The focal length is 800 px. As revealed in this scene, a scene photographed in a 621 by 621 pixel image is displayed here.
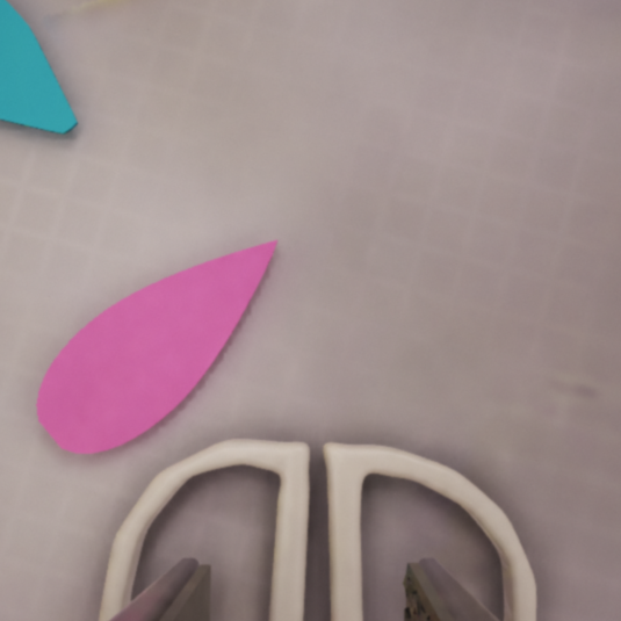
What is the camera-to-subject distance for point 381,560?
17.2 centimetres

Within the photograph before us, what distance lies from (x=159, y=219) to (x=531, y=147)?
86mm

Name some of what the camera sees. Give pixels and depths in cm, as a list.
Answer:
- pink petal (128, 366): 17.4 cm
- white scissors (345, 569): 16.0 cm

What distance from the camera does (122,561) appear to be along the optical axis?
0.527ft

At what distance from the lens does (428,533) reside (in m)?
0.172

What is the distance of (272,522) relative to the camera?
17.3 cm

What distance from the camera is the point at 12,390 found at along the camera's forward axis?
17.8 cm

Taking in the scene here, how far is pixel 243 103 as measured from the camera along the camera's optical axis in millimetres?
185

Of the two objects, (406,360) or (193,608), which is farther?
(406,360)

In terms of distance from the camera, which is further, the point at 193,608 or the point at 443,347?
the point at 443,347

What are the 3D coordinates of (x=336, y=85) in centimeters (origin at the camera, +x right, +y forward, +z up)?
(0.6, 18.5, 5.2)

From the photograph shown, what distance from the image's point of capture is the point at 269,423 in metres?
0.176

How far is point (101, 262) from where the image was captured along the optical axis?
181mm

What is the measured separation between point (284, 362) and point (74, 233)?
0.056 m

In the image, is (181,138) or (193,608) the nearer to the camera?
(193,608)

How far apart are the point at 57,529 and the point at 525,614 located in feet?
0.328

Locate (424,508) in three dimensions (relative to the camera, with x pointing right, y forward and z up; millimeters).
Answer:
(25, 173, -43)

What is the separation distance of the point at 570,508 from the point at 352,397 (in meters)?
0.053
